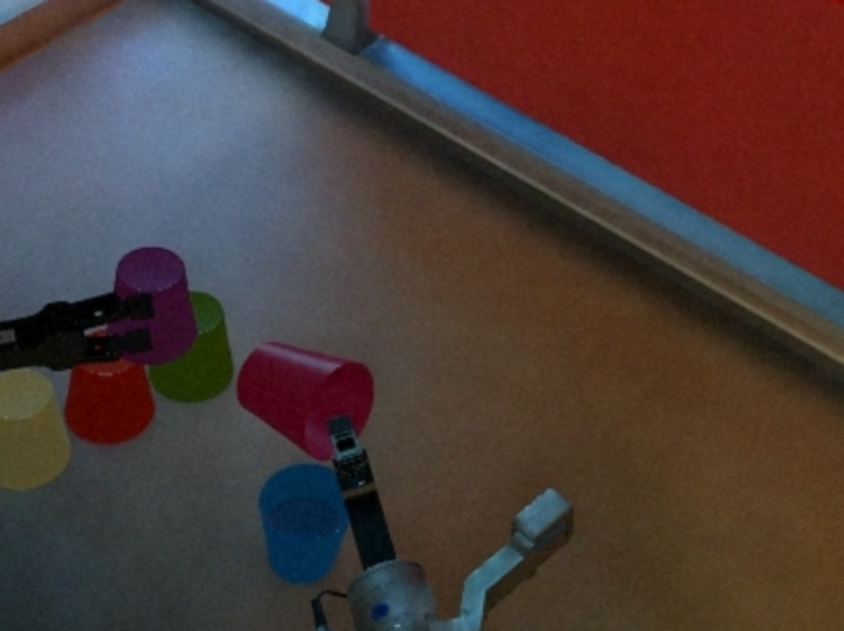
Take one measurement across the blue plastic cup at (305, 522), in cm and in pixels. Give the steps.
Physical size: about 10.0 cm
Opposite edges: (295, 464), (316, 581)
Apparent size = sqrt((316 - 295)^2 + (581 - 464)^2) = 119 px
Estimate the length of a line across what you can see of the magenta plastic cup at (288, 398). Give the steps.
Physical size: about 10.2 cm
Opposite edges: (237, 386), (368, 418)
Apparent size = sqrt((368 - 237)^2 + (418 - 386)^2) = 135 px
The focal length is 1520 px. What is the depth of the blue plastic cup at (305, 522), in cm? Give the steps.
Distance from the camera = focal length * physical size / apparent size = 1520 * 10.0 / 119 = 127.7 cm
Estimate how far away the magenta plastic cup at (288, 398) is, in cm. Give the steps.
Distance from the camera = focal length * physical size / apparent size = 1520 * 10.2 / 135 = 114.8 cm
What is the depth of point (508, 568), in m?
1.067
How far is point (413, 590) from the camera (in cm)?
104.4
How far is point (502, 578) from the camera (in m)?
1.063
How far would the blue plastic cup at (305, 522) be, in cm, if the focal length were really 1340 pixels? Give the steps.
Distance from the camera = focal length * physical size / apparent size = 1340 * 10.0 / 119 = 112.6 cm
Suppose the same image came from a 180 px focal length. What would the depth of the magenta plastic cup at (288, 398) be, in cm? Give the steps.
Distance from the camera = focal length * physical size / apparent size = 180 * 10.2 / 135 = 13.6 cm
